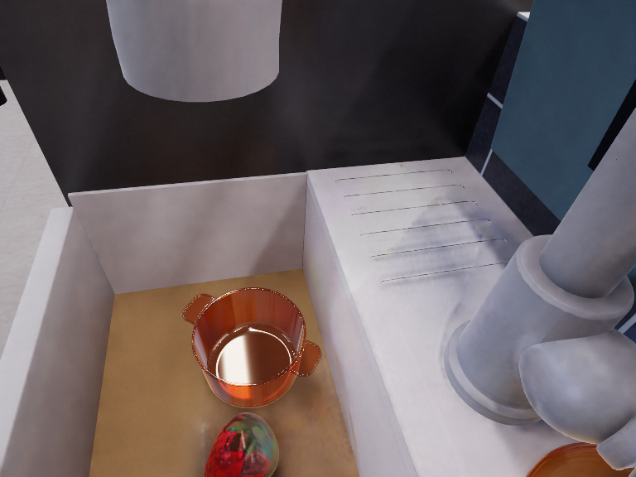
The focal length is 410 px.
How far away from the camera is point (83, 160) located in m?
0.241

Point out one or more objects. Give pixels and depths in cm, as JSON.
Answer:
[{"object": "reddish-orange translucent pot", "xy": [247, 356], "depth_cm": 28.8}]

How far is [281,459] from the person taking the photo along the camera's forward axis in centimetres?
24.5

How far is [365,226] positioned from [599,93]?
13.1cm

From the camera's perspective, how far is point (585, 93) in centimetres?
15.5

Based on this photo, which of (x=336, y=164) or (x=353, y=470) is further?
(x=336, y=164)

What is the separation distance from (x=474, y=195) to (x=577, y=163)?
11.2 centimetres

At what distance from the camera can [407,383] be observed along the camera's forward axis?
0.176 metres

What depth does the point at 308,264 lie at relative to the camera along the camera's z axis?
32.3 cm

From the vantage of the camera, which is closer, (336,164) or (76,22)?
(76,22)

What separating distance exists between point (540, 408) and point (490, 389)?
0.029 m

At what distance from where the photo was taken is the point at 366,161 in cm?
29.1

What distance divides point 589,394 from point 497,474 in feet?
0.180

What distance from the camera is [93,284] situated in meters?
0.277

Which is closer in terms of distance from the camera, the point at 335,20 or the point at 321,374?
the point at 335,20

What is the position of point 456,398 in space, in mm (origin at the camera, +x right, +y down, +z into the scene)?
(59, 68, 173)

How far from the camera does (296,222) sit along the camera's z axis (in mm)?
312

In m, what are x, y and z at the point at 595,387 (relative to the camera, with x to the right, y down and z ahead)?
(0.082, 0.044, 0.120)
